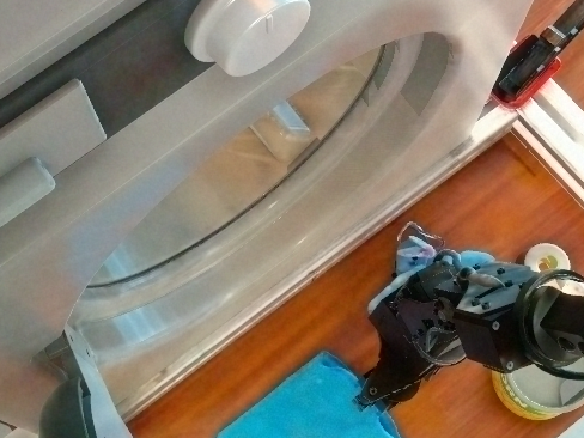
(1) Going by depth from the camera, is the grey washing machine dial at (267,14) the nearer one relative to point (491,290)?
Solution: Yes
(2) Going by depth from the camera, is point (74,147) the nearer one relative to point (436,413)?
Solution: Yes
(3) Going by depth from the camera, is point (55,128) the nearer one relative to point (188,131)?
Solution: Yes
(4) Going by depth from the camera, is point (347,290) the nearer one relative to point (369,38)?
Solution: No
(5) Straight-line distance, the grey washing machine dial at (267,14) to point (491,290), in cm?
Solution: Approx. 24.0 cm
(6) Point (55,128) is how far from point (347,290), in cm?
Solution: Approx. 46.0 cm
